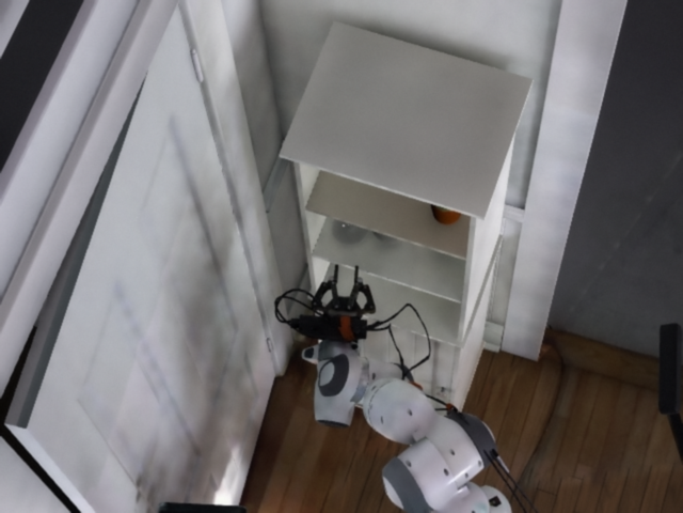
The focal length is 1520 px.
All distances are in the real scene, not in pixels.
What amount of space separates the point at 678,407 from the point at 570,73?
0.659m

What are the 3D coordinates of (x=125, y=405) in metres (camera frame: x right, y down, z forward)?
(-0.397, 0.273, 2.800)

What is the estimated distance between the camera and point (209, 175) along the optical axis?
3043 millimetres

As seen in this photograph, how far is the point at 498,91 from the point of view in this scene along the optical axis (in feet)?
9.601

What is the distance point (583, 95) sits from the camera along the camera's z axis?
2.957 meters

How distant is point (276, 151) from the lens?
11.821 ft

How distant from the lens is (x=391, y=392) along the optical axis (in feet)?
9.186

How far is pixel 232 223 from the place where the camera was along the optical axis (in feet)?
10.997

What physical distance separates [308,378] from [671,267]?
44.13 inches

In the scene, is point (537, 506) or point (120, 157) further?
point (537, 506)

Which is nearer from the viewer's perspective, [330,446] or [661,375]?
[661,375]

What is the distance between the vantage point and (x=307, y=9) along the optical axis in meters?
3.033

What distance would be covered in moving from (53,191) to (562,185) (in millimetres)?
1411

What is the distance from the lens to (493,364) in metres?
4.405

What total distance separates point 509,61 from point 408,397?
2.277ft

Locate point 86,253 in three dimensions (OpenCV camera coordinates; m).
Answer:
(-0.393, -0.004, 2.352)

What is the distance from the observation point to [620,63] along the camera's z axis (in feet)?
15.636

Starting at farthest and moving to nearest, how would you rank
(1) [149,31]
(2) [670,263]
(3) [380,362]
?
1. (2) [670,263]
2. (3) [380,362]
3. (1) [149,31]

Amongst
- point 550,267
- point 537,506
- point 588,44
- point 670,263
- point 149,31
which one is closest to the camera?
point 149,31

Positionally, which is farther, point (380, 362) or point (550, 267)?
point (550, 267)

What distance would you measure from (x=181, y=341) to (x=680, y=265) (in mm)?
1925

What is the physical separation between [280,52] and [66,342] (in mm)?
1095

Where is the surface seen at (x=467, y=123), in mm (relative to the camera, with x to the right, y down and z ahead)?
(241, -253, 2902)
